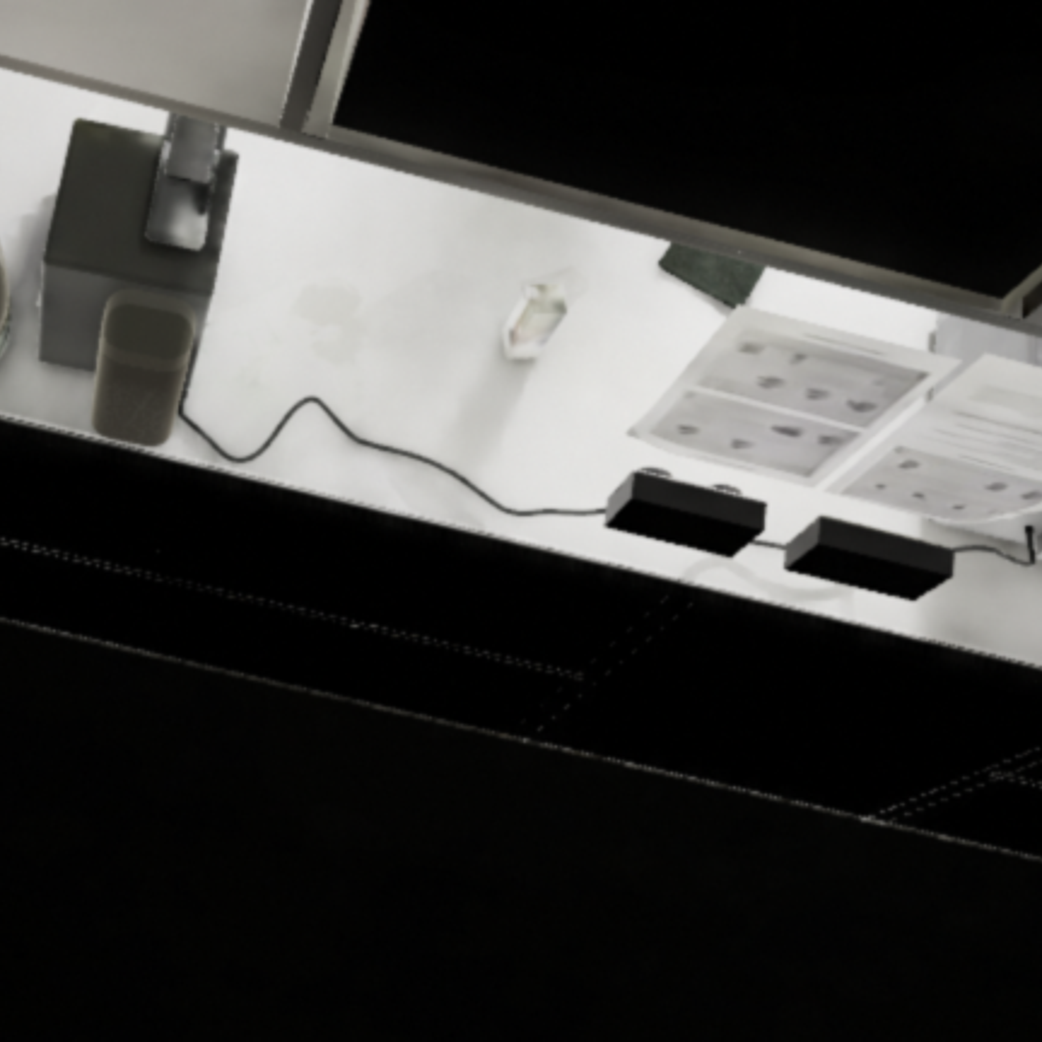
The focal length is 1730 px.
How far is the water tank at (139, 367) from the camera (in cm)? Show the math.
Real size ≈ 9.3 cm
Endpoints: (96, 359), (185, 376)
Apparent size = √((185 − 96)² + (376 − 359)²) = 91 px
Depth = focal length × real size / apparent size = 1730 × 9.3 / 91 = 176.8 cm
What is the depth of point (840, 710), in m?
2.32
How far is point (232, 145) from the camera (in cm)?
211.5
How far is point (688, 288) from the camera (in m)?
2.15
